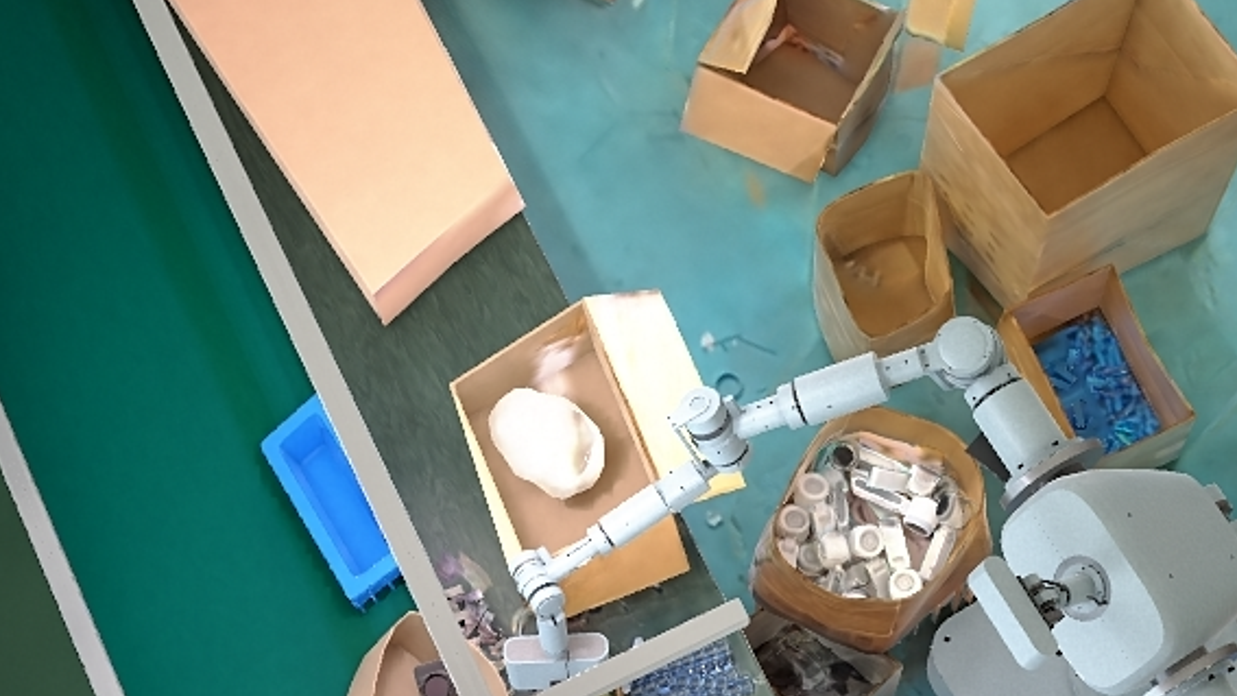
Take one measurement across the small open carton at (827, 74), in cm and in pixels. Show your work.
True span ≈ 39.5 cm
Edges: (726, 13), (883, 109)
Apparent span = √((883 - 726)² + (109 - 13)²) = 184 px
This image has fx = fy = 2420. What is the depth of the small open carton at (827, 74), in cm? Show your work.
Depth = focal length · true span / apparent span = 2420 · 39.5 / 184 = 519.5 cm
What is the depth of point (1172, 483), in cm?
345.6
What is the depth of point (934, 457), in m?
4.364
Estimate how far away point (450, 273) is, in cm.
416.8
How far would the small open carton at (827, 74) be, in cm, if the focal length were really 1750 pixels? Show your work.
Depth = focal length · true span / apparent span = 1750 · 39.5 / 184 = 375.7 cm
